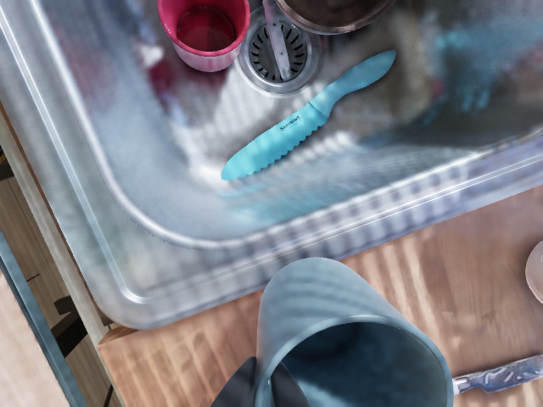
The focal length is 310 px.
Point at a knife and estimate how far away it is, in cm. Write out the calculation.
Position in the image: (512, 374)
Endpoints: (496, 367), (502, 389)
Span in the image = sqrt((502 - 496)^2 + (389 - 367)^2) = 23 px
True span: about 2.1 cm
Depth = focal length * true span / span in the image = 310 * 2.1 / 23 = 28.3 cm
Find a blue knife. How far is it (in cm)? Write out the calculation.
Position in the image: (264, 150)
Endpoints: (224, 180), (395, 55)
Span in the image = sqrt((395 - 224)^2 + (180 - 55)^2) = 212 px
True span: about 27.8 cm
Depth = focal length * true span / span in the image = 310 * 27.8 / 212 = 40.7 cm
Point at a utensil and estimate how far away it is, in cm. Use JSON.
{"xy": [271, 14], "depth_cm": 39.6}
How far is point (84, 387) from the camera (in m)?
1.202
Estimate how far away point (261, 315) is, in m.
0.180
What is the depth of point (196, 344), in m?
0.261
